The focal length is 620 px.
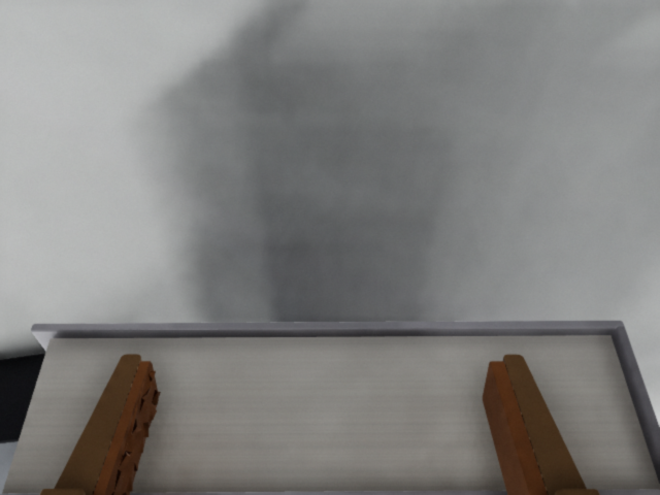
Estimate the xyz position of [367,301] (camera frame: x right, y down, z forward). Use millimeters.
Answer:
(16, 23, 264)

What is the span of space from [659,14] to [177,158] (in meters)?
0.141

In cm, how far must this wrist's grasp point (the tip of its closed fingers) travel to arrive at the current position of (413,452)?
2.7

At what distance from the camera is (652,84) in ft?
0.571

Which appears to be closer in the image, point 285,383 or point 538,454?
point 538,454

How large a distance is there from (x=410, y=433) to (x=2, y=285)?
19.0 centimetres

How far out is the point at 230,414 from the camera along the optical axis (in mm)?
147

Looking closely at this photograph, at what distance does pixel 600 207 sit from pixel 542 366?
3.40 inches

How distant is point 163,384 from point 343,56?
9.7 cm

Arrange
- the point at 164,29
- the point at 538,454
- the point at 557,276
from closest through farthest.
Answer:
the point at 538,454 → the point at 164,29 → the point at 557,276

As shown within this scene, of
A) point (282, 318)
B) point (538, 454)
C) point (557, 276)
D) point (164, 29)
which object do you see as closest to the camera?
point (538, 454)

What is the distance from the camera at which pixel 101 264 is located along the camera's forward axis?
242mm

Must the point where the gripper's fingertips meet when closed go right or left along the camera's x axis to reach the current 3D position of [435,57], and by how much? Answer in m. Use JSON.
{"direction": "right", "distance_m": 0.030}

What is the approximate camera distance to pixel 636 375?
149mm

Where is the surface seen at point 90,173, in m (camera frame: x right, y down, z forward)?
(-0.078, -0.024, 0.202)

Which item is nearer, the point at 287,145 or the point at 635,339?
the point at 287,145

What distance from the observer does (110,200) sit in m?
0.212

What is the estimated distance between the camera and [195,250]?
23.5 centimetres

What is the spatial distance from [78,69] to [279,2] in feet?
0.196

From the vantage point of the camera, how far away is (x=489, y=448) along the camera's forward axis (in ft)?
0.464

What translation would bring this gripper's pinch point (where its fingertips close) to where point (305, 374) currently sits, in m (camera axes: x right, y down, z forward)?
(-0.004, 0.002, 0.016)

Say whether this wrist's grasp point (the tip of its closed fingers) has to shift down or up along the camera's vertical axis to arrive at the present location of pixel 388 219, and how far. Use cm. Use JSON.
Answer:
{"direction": "up", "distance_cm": 3.9}

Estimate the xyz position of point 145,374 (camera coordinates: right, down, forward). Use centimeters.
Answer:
(-3.9, 2.7, 13.0)

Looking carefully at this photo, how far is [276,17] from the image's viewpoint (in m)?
0.157

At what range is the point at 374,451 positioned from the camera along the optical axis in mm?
141

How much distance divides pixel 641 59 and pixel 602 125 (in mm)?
24

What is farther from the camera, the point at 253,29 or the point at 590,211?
the point at 590,211
